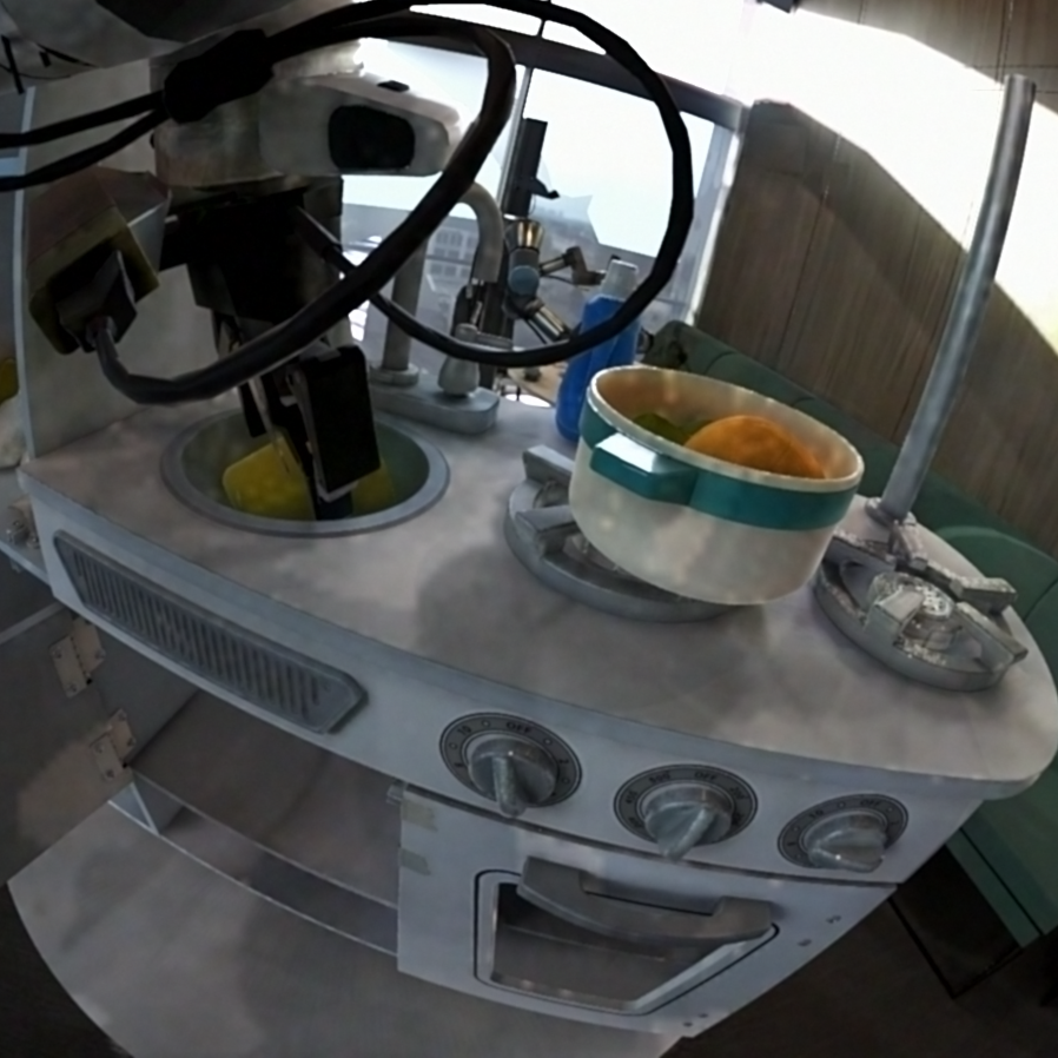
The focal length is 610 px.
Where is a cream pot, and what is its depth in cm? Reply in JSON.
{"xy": [667, 524], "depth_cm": 21.2}
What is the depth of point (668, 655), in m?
0.231
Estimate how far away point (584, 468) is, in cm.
24.3
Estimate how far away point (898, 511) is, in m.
0.405
